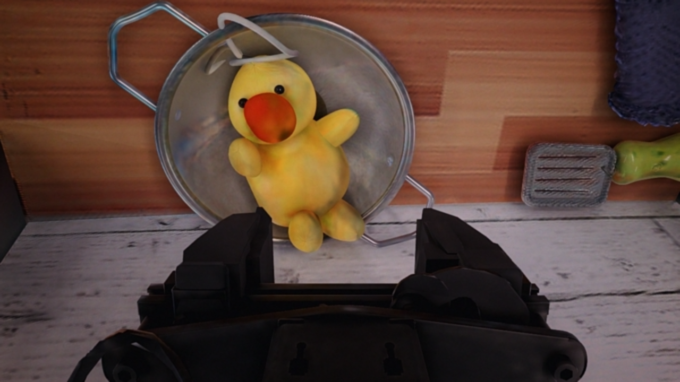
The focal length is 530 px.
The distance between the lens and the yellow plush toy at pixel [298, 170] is 20.1 centimetres.
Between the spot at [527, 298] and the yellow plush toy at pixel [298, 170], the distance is 10.3 centimetres.
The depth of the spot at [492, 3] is 21.0 centimetres.
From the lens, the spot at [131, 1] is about 19.7 centimetres away.
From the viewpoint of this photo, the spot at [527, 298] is 12.5 centimetres away.
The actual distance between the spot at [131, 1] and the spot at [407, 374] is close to 17.4 centimetres.
